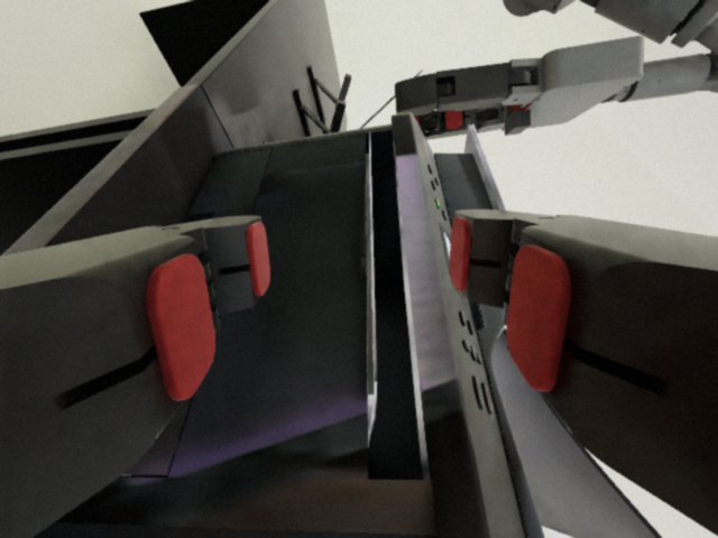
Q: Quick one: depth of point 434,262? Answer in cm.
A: Looks like 20.0 cm.
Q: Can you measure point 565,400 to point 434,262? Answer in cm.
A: I get 14.0 cm.
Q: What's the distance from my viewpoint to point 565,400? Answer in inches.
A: That's 2.5 in.
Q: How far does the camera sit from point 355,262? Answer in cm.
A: 21.3 cm or so.
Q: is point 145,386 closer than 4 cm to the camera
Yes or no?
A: no
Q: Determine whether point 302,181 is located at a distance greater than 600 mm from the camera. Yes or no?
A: no
